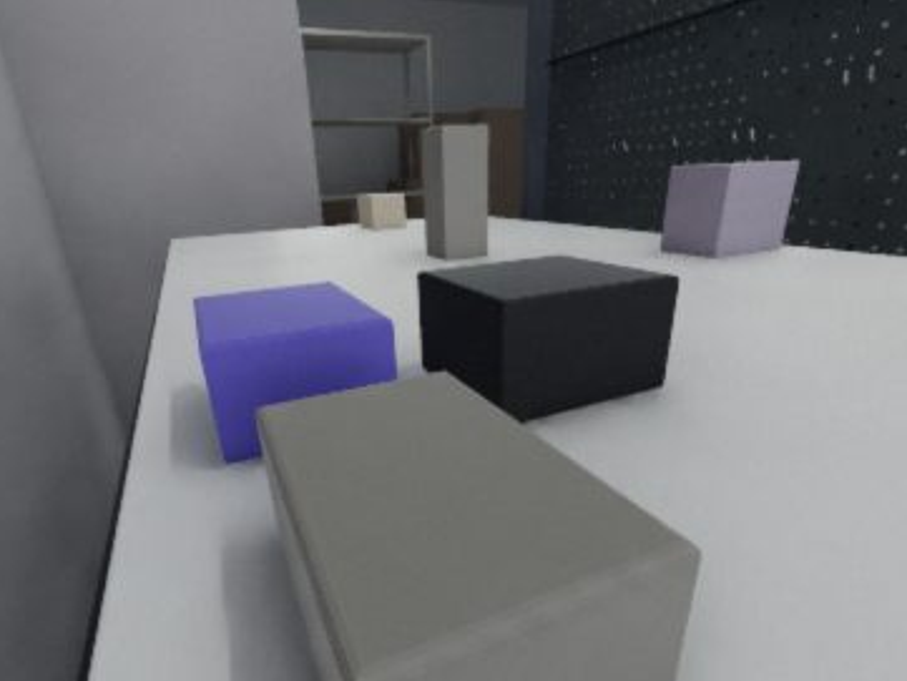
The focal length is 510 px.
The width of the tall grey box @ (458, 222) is 2.5 inches.
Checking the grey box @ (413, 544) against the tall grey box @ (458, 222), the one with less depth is the grey box.
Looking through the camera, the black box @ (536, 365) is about 6.9 inches away.
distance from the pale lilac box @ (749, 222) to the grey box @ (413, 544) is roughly 21.0 inches
